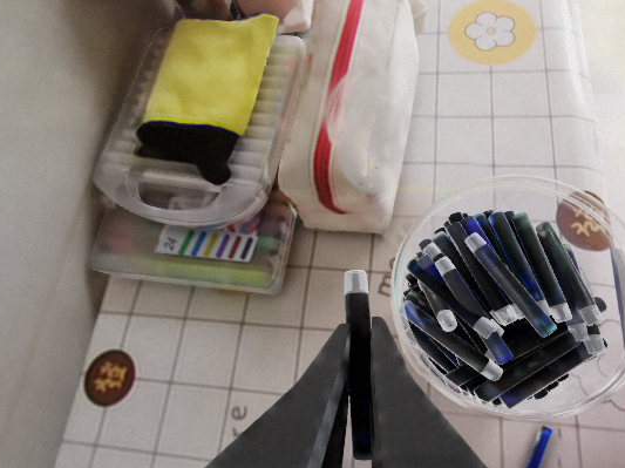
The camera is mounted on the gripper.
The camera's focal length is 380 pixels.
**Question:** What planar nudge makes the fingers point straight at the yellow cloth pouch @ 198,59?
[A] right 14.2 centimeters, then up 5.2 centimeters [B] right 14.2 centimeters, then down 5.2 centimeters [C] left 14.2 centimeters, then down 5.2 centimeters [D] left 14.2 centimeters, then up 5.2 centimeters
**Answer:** [D] left 14.2 centimeters, then up 5.2 centimeters

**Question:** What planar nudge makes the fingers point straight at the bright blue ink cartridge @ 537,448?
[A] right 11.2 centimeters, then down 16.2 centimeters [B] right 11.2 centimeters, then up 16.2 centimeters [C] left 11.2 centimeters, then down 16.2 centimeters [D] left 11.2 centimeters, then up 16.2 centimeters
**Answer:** [A] right 11.2 centimeters, then down 16.2 centimeters

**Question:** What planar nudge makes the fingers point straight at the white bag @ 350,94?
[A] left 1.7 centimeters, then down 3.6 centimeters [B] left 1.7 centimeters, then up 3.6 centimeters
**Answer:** [B] left 1.7 centimeters, then up 3.6 centimeters

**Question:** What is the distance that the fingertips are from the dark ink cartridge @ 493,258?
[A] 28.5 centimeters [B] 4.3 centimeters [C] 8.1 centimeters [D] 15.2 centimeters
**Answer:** [C] 8.1 centimeters

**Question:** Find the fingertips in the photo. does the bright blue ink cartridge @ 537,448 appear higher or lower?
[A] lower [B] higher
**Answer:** [A] lower

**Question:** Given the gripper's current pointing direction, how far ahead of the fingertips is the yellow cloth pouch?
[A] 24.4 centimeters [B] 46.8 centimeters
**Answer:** [A] 24.4 centimeters

